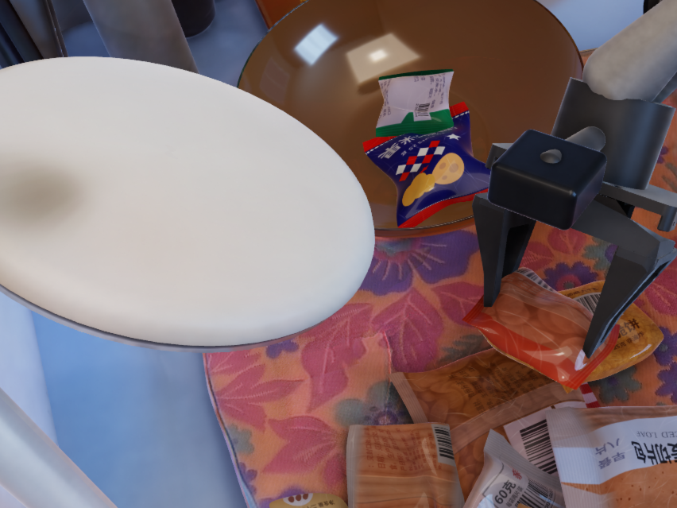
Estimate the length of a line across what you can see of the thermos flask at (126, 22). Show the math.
Actual span ≈ 6.9 cm
Endpoints: (99, 33), (172, 4)
Apparent span = sqrt((172 - 99)^2 + (33 - 4)^2) = 79 px
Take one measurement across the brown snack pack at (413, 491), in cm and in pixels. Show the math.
Actual span ≈ 7.6 cm
Endpoints: (348, 494), (461, 490)
Apparent span = sqrt((461 - 348)^2 + (494 - 490)^2) = 113 px
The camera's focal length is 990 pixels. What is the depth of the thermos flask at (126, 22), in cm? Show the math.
Distance = focal length * actual span / apparent span = 990 * 6.9 / 79 = 86.5 cm
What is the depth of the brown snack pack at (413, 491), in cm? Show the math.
Distance = focal length * actual span / apparent span = 990 * 7.6 / 113 = 66.6 cm
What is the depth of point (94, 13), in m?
0.850
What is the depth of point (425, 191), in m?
0.774
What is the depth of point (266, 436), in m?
0.702
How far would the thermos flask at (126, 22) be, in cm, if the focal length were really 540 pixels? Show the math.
Distance = focal length * actual span / apparent span = 540 * 6.9 / 79 = 47.2 cm
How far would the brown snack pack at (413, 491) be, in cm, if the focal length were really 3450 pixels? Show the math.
Distance = focal length * actual span / apparent span = 3450 * 7.6 / 113 = 232.0 cm
